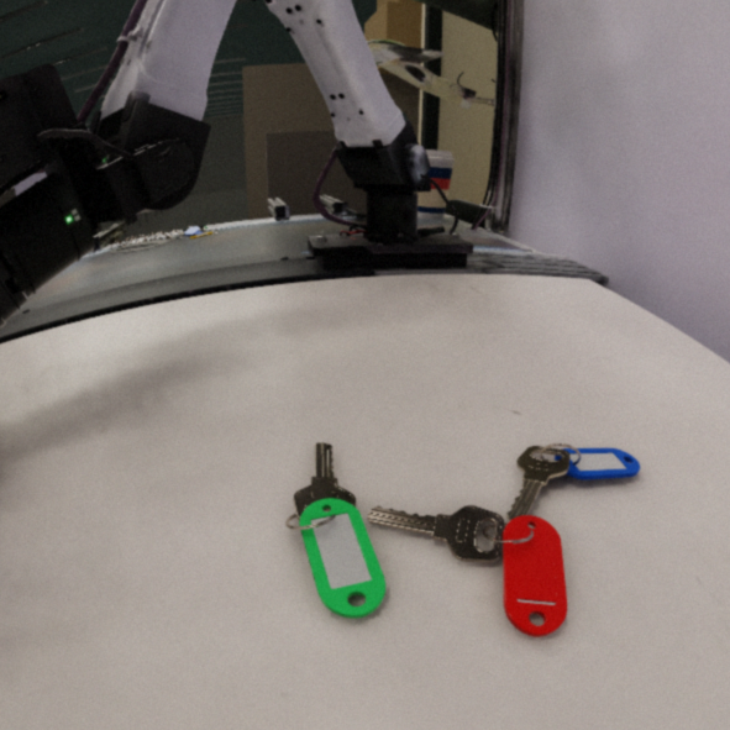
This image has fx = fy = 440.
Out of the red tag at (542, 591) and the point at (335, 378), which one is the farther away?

the point at (335, 378)

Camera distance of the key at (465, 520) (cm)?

15.2 centimeters

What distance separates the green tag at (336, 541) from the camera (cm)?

14.2 centimeters

